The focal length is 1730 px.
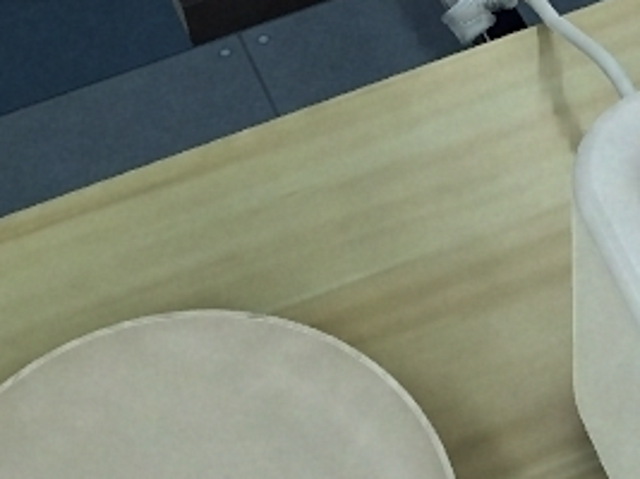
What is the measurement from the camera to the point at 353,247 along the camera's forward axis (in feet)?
2.51

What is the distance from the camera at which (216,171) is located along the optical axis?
2.629 ft

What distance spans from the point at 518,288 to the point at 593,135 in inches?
6.52

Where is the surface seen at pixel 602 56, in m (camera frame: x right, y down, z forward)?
(0.122, -0.079, 0.740)

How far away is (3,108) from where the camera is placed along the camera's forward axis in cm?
182.0

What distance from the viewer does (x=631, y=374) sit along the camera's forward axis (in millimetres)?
571

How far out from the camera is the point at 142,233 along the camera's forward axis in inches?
30.91

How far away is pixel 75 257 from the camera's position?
0.78m

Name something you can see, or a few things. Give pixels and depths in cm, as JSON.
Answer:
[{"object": "white power cord", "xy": [619, 85], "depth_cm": 72.6}]

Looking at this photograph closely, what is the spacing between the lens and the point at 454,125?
800 millimetres

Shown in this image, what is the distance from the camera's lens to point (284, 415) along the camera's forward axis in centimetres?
71.1

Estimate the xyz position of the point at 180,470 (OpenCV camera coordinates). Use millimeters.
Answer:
(-56, 93, 703)

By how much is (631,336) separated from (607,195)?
48 mm
